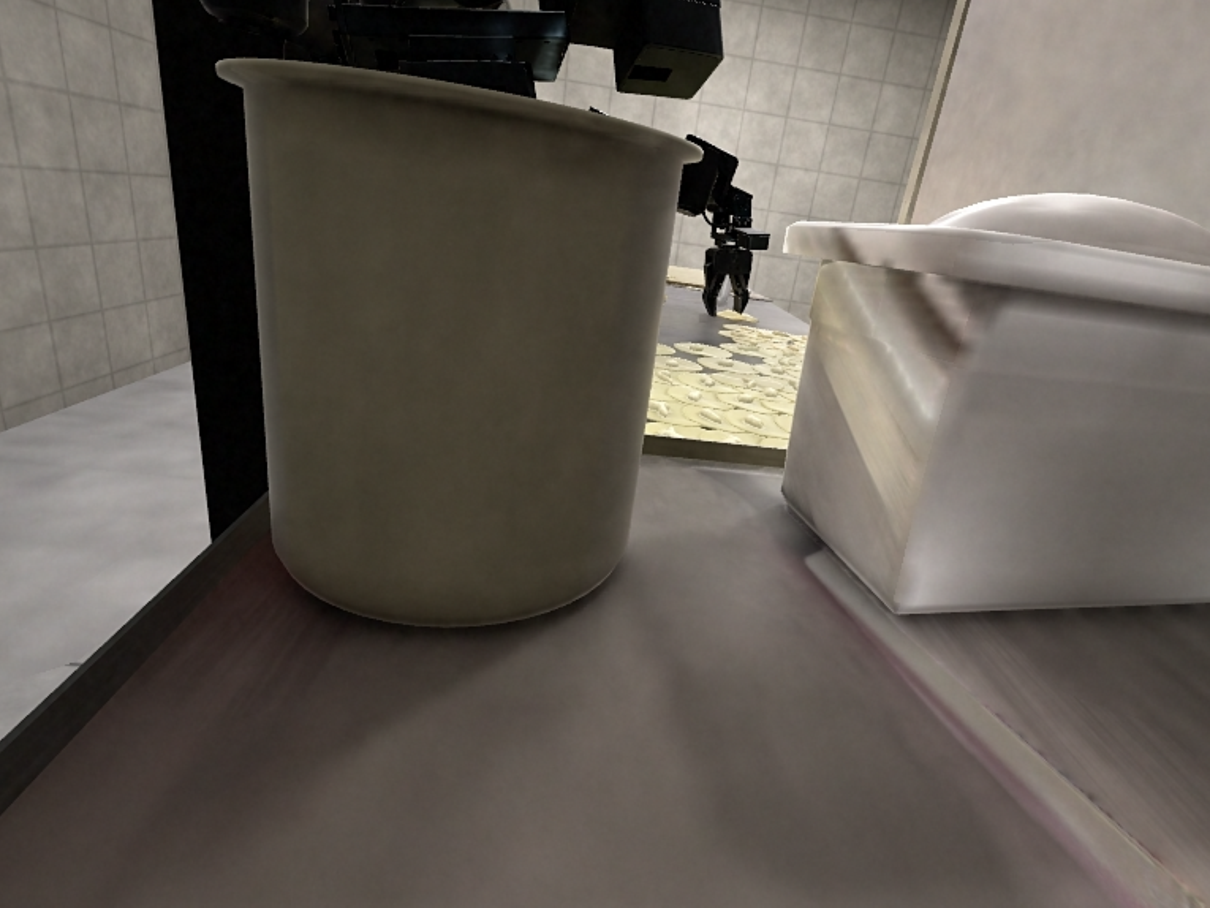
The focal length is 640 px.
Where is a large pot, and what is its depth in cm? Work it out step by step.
Location: (491, 481)
Opposite edges: (361, 615), (463, 85)
Span in the image = sqrt((463 - 361)^2 + (615 - 85)^2) = 540 px
Real span ≈ 20.0 cm
Distance = focal length * real span / span in the image = 640 * 20.0 / 540 = 23.7 cm
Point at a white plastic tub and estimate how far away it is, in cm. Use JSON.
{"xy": [975, 383], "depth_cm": 29.0}
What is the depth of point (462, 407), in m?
0.236
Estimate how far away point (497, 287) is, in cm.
22.4
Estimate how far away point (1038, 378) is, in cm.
29.7
